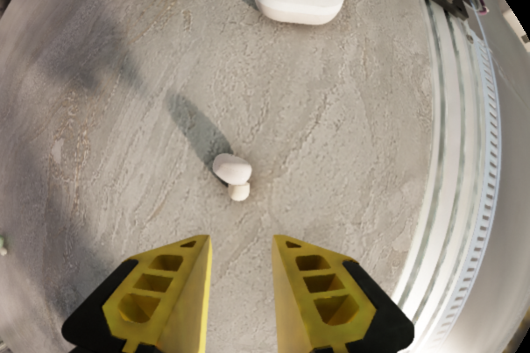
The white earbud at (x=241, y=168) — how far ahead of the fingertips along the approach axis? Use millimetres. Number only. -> 30
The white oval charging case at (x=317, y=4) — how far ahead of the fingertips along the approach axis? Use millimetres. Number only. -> 69
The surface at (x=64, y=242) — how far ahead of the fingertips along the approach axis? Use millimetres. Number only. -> 21
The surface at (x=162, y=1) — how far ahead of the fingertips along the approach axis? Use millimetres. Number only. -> 115
